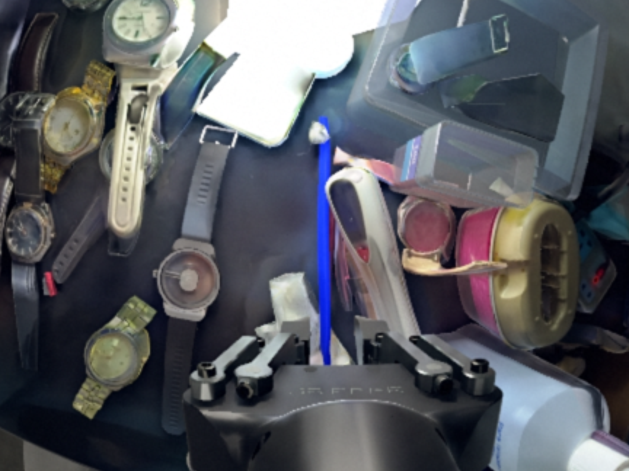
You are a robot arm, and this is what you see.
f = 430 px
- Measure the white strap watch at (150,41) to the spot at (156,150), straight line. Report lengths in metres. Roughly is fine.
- 0.08 m
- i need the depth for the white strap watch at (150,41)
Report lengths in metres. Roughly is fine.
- 0.26 m
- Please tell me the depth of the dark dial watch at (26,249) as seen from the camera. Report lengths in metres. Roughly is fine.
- 0.28 m
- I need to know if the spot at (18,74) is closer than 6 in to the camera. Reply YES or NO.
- NO
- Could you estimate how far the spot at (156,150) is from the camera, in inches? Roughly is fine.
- 11 in
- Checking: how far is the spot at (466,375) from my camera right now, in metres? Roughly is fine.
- 0.11 m
